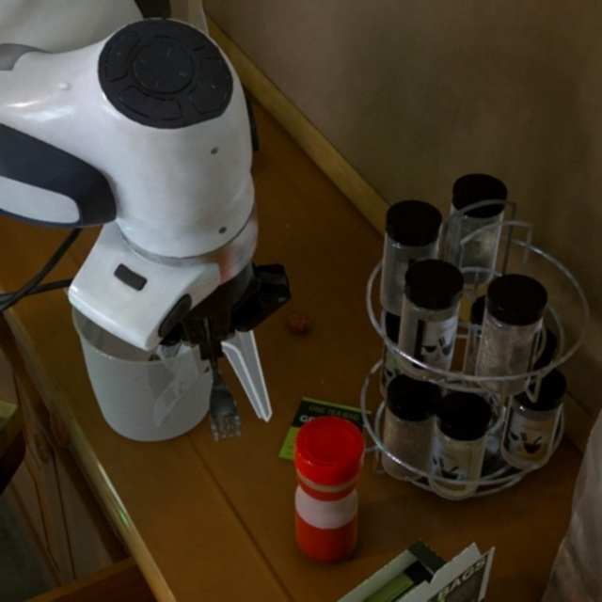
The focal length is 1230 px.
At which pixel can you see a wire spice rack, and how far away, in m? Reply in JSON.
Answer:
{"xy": [493, 454], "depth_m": 1.087}

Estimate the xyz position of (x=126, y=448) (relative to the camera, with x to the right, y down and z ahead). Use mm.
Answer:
(-155, 131, 1096)

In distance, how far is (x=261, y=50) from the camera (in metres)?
1.465

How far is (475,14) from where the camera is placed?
42.17 inches

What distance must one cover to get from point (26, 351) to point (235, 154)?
1.919ft

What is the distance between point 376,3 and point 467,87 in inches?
6.30

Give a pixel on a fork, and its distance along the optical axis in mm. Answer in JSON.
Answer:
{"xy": [228, 406], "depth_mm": 941}

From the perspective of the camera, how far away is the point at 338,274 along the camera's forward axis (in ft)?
4.182

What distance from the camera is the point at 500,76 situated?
1063 mm

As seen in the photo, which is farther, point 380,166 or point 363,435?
point 380,166

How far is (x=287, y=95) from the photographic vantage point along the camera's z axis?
1.437 metres

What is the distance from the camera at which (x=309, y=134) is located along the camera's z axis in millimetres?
1407

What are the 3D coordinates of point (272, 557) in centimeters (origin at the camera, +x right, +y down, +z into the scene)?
(-2.4, 21.0, 101.3)

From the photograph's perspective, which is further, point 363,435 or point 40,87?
point 363,435

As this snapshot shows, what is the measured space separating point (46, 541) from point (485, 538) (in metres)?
1.020

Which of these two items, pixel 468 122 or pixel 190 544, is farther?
pixel 468 122

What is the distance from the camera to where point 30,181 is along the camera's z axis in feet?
2.228

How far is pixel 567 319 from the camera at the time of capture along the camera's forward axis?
1.070 metres

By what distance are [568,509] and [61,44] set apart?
0.605 m
